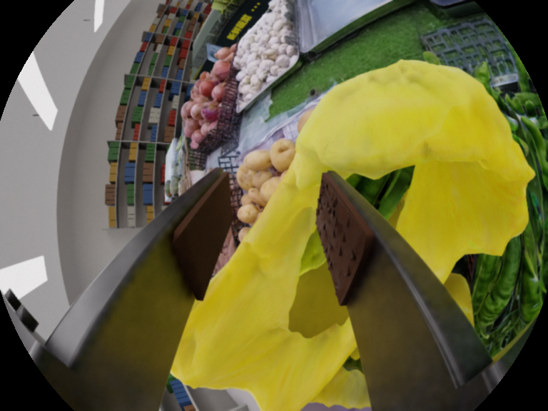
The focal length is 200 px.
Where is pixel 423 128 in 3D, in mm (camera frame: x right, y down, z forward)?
(69, -35, 68)

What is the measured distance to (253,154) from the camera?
605mm

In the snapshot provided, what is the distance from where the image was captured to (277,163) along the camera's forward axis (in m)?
0.55

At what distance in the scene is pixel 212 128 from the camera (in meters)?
0.78

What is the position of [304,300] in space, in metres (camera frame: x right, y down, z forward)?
(0.041, 0.128, 0.242)

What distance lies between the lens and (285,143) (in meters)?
0.53

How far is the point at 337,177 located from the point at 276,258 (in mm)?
111

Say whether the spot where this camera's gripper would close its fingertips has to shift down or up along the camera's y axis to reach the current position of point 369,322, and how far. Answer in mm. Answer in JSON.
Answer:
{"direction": "down", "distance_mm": 29}

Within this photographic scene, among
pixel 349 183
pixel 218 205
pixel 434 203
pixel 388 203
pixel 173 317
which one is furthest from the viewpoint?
pixel 349 183

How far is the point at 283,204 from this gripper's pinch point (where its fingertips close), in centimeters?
6.9

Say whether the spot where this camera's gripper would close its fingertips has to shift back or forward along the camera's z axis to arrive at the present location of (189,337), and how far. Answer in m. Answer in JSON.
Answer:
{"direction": "forward", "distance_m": 0.035}

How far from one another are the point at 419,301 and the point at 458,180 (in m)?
0.20

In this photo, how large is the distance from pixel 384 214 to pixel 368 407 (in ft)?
4.46

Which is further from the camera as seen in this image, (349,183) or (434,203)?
(349,183)

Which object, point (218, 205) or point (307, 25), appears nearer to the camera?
point (218, 205)

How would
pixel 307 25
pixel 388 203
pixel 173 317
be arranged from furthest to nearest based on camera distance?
pixel 307 25 → pixel 388 203 → pixel 173 317

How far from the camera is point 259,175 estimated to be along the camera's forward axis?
0.64m

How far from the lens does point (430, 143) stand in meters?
0.06

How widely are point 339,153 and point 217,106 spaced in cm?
88.7

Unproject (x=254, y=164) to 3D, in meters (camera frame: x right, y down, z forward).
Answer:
(-0.062, -0.129, 0.612)

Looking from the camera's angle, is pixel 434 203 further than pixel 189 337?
Yes

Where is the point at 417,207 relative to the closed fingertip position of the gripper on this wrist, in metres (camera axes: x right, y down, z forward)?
(0.129, 0.005, 0.059)

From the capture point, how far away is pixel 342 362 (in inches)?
4.95

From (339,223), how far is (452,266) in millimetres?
127

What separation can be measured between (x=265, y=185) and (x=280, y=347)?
1.582 ft

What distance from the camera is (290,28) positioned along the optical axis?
51.0cm

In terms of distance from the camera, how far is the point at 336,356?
13.2 centimetres
